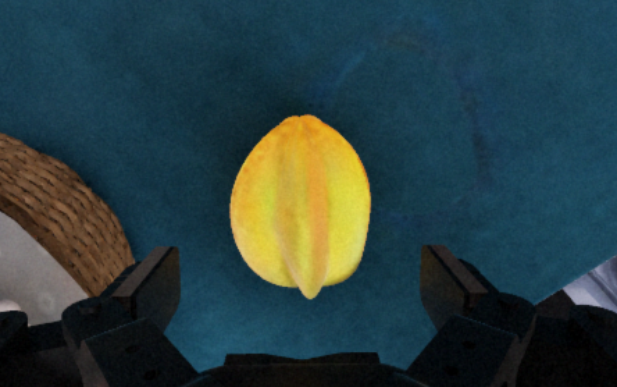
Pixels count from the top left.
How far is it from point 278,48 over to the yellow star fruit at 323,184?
About 7.5 cm.
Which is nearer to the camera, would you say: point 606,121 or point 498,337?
Point 498,337.
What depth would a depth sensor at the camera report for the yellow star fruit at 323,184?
About 18.8 cm.
